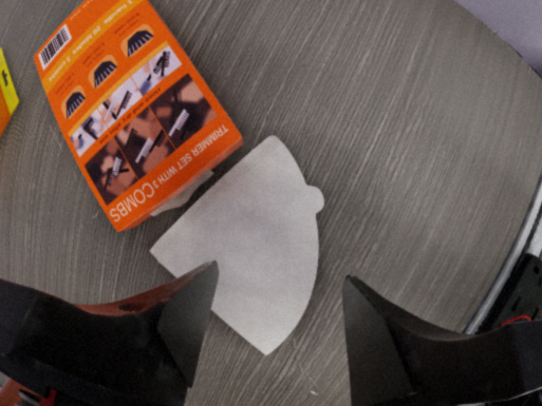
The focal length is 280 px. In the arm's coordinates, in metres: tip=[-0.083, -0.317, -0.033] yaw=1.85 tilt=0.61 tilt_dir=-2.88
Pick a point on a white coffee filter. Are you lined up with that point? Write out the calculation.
White coffee filter: pixel (282, 234)
Going straight down, the gripper lands at: (282, 246)
Offset right in the image ~ 0.000 m
Offset up in the image ~ 0.007 m
Image right, in the arm's axes = (cos(yaw), sin(yaw)) = (cos(1.85), sin(1.85)) = (-0.276, 0.961)
Image up, in the arm's axes = (-sin(yaw), cos(yaw)) = (-0.961, -0.276)
Move = offset right * image right + offset up * image up = 0.000 * (-0.276, 0.961) + 0.007 * (-0.961, -0.276) = (-0.007, -0.002) m
Goal = tip + move = (-0.083, -0.317) + (-0.007, -0.002) = (-0.090, -0.319) m
Distance to move = sqrt((-0.007)**2 + (-0.002)**2) = 0.007 m
Lined up (within 0.02 m)? 0.007 < 0.02, so yes
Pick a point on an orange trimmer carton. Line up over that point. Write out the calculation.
Orange trimmer carton: pixel (108, 54)
Going straight down, the gripper lands at: (282, 246)
Offset right in the image ~ -0.122 m
Offset up in the image ~ 0.126 m
Image right, in the arm's axes = (cos(yaw), sin(yaw)) = (cos(1.85), sin(1.85)) = (-0.276, 0.961)
Image up, in the arm's axes = (-sin(yaw), cos(yaw)) = (-0.961, -0.276)
Move = offset right * image right + offset up * image up = -0.122 * (-0.276, 0.961) + 0.126 * (-0.961, -0.276) = (-0.087, -0.152) m
Goal = tip + move = (-0.083, -0.317) + (-0.087, -0.152) = (-0.170, -0.469) m
Distance to move = sqrt((-0.087)**2 + (-0.152)**2) = 0.175 m
Lined up already (within 0.02 m)? 0.175 >= 0.02, so no
